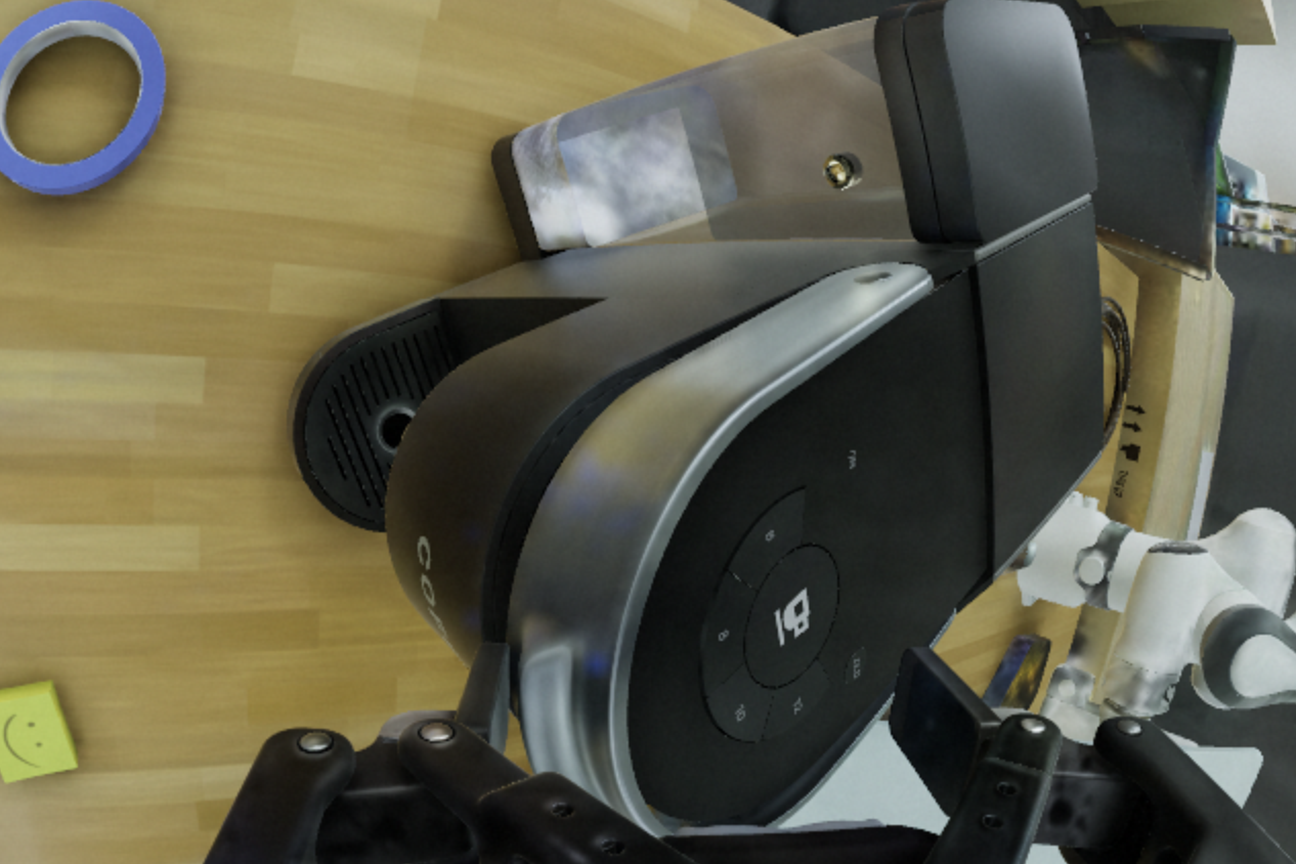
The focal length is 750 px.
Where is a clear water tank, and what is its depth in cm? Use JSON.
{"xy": [791, 103], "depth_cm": 22.5}
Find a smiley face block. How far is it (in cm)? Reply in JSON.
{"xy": [11, 721], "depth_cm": 32.2}
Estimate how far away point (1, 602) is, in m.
0.33
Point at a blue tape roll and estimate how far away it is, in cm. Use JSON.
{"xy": [105, 160], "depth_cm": 29.5}
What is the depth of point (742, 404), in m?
0.14
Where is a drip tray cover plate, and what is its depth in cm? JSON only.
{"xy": [320, 422], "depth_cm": 37.4}
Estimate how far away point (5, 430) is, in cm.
31.3
